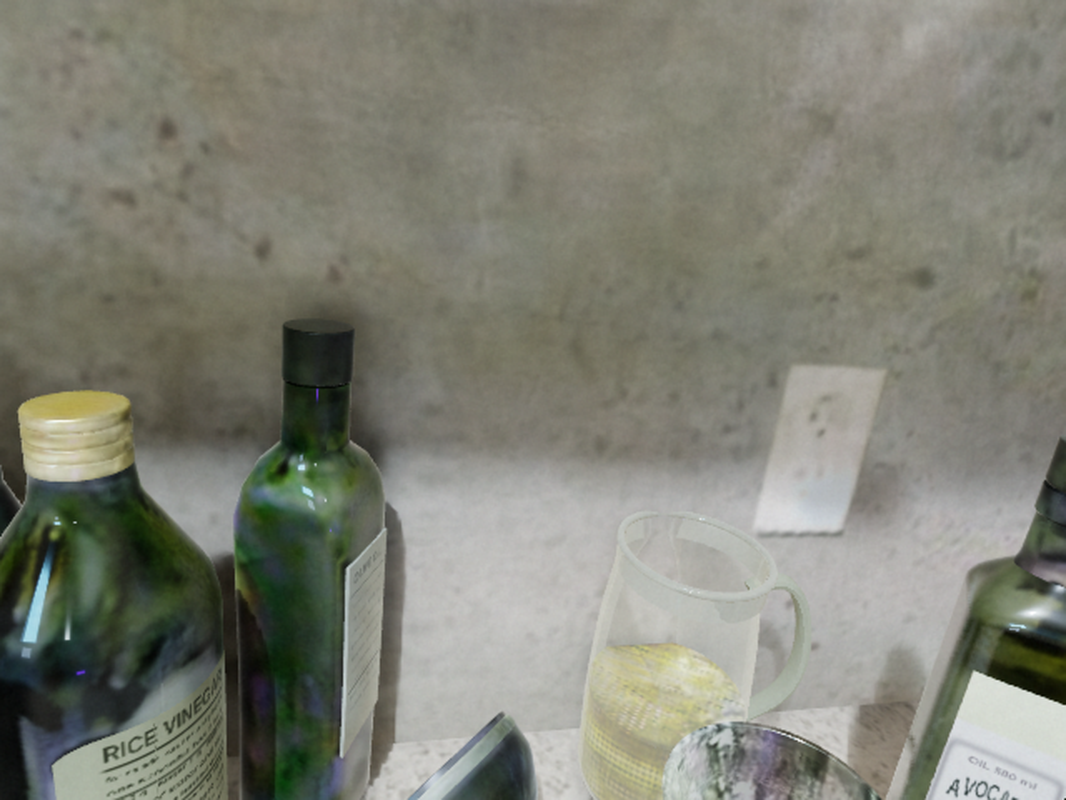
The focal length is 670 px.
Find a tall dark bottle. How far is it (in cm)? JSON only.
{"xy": [283, 652], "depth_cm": 31.5}
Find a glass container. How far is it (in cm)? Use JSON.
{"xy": [693, 680], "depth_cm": 34.4}
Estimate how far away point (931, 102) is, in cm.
36.8
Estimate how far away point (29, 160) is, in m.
0.286
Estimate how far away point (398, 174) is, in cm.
32.0
